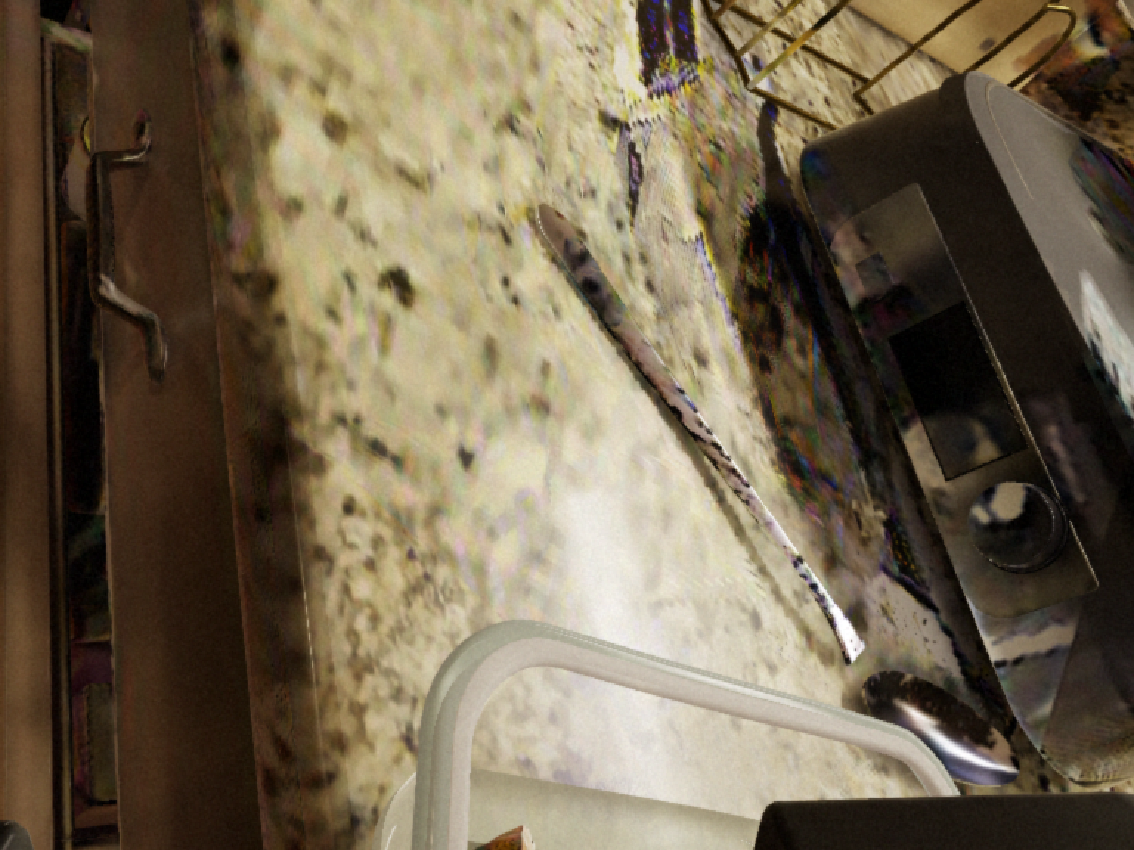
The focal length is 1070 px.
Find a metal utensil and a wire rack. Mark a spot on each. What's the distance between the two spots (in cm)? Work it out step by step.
Metal utensil: pixel (643, 351), depth ~ 37.1 cm
Wire rack: pixel (737, 58), depth ~ 53.6 cm
Offset in the image plane ~ 16.8 cm
Depth offset = 53.6 - 37.1 = 16.5 cm
Straight-line distance = sqrt(offset in the image plane**2 + depth offset**2) = sqrt(16.8**2 + 16.5**2) = 23.5 cm
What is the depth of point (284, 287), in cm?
28.9
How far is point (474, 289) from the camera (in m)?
0.337
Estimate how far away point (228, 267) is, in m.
0.295
